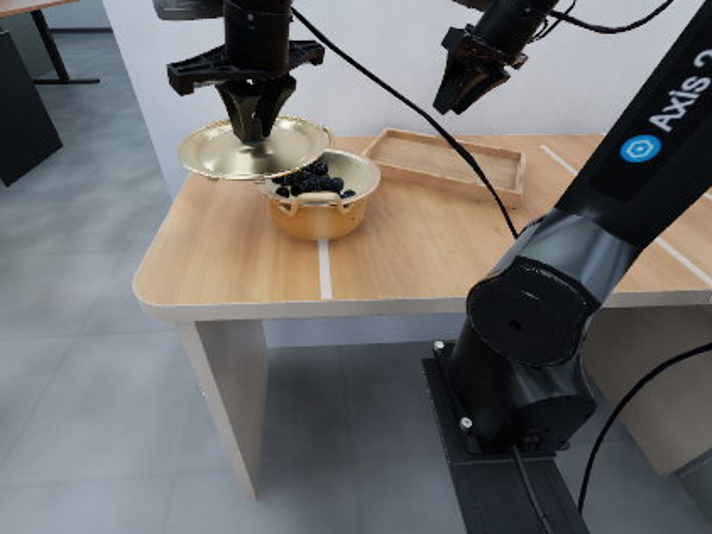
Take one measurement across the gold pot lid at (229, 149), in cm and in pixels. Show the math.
True size ≈ 16.6 cm
Edge pixels: (177, 149), (324, 149)
Size in pixels = 324 - 177 = 147 px
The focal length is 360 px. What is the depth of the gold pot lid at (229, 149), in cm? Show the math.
Depth = focal length × true size / size in pixels = 360 × 16.6 / 147 = 40.7 cm
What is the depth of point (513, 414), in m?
0.226
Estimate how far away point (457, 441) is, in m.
0.280
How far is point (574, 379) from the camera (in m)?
0.222
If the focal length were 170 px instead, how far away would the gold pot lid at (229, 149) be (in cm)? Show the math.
Depth = focal length × true size / size in pixels = 170 × 16.6 / 147 = 19.2 cm
